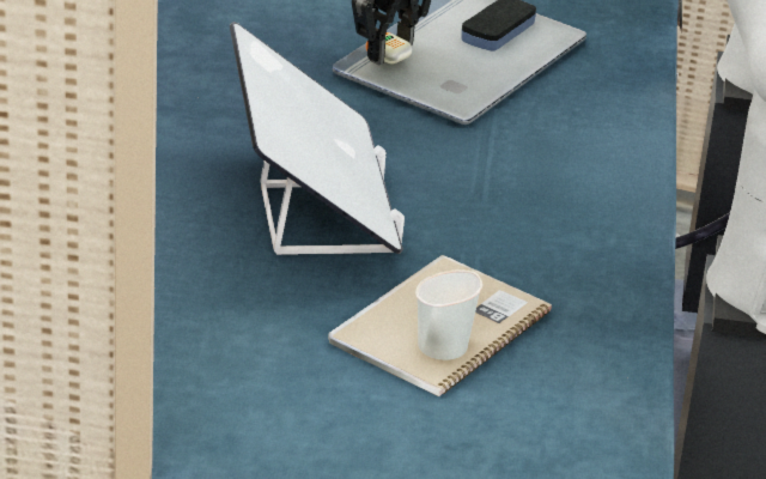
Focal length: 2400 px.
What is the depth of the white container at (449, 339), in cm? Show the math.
Physical span ~ 9.7 cm
Edges: (432, 358), (453, 270)
Span in pixels = sqrt((453 - 432)**2 + (358 - 270)**2) = 90 px
Distance = focal length * physical span / span in pixels = 2400 * 9.7 / 90 = 258.7 cm
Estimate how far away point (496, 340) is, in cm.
261.0
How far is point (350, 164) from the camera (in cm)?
276.9
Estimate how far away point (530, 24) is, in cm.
320.4
